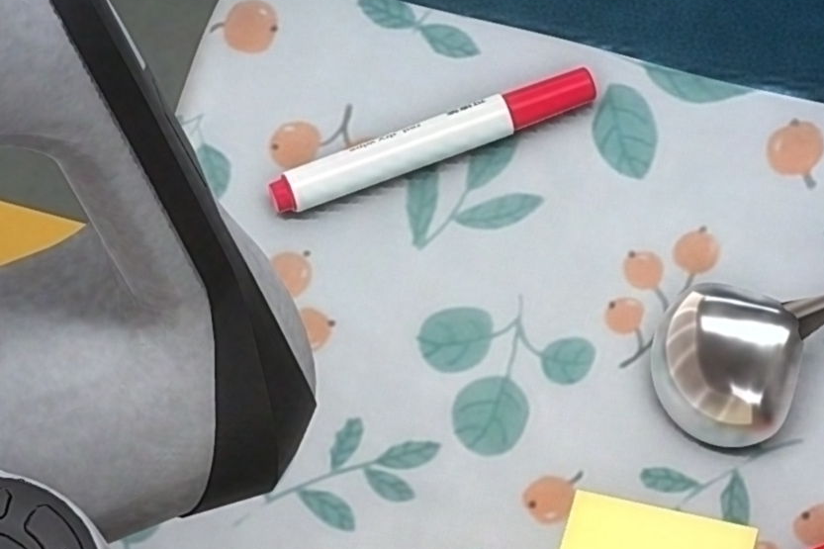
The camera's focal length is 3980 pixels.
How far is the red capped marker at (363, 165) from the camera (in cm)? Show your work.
Real size ≈ 10.4 cm
Edge pixels: (272, 199), (509, 112)
Size in pixels = sqrt((509 - 272)^2 + (199 - 112)^2) = 252 px
Distance from the camera = focal length * real size / size in pixels = 3980 * 10.4 / 252 = 164.3 cm
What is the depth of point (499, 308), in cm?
160.5
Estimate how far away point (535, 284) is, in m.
1.610
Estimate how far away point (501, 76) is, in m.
1.656
